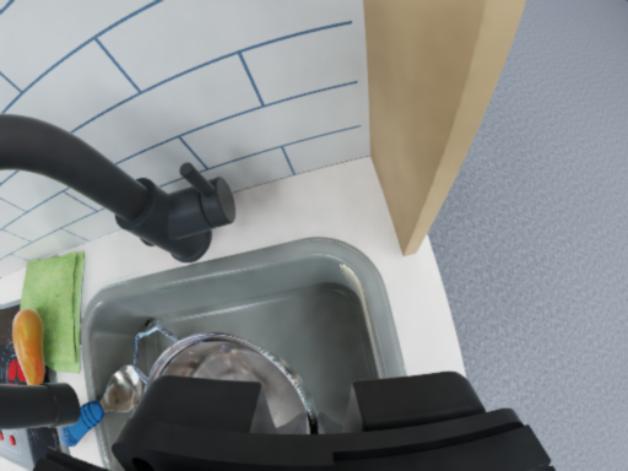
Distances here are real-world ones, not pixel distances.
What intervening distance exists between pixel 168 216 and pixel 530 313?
0.902 m

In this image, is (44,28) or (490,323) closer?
(44,28)

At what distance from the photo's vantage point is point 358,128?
18.2 cm

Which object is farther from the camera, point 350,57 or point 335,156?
point 335,156

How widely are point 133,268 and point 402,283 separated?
0.654 ft

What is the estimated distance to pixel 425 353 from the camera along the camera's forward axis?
16.7 centimetres

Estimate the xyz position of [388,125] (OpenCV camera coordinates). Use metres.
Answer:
(0.034, -0.050, 0.135)

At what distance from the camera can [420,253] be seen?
7.33 inches

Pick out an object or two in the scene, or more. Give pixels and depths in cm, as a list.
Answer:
- drumstick [34,372]: 17.6 cm
- green napkin [57,310]: 21.0 cm
- tap lever [220,195]: 16.7 cm
- tap spout [59,162]: 9.5 cm

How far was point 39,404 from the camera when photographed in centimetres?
9.2

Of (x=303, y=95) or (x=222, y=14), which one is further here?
(x=303, y=95)

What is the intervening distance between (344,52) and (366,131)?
6.7 cm

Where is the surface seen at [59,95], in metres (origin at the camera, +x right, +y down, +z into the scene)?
(-0.117, -0.065, 0.100)

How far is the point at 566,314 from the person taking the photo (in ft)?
2.235

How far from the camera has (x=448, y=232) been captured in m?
0.823

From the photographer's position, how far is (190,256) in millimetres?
205

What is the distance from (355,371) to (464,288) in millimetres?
658

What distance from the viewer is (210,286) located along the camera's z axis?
212 millimetres
